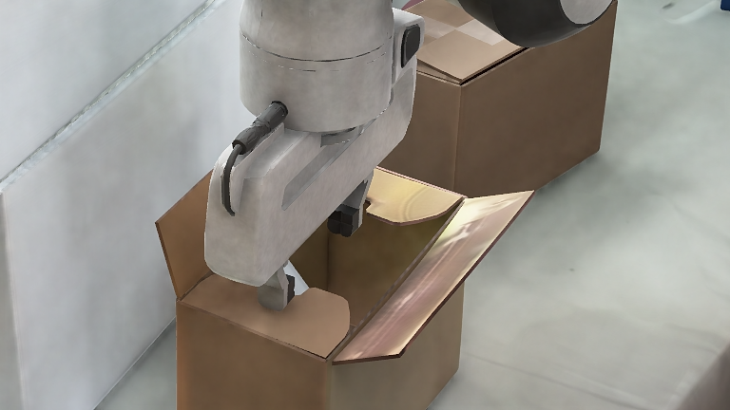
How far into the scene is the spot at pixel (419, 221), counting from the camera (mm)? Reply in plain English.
That's 1177 mm.
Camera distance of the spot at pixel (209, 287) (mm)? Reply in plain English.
The depth is 1103 mm.
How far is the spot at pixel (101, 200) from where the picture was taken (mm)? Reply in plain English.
Approximately 1167 mm.
